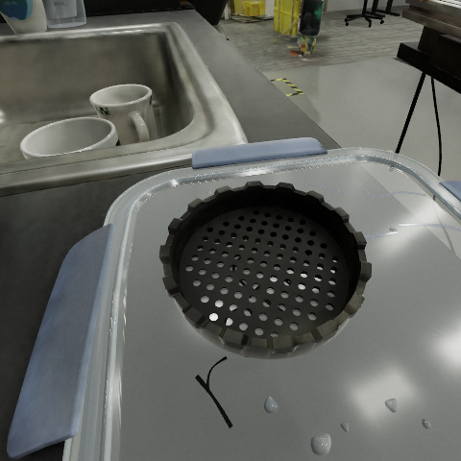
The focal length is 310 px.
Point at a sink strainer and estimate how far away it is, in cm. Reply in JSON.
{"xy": [242, 219], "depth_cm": 13.6}
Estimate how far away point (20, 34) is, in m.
0.551
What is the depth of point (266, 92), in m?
0.305
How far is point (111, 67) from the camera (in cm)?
59.7
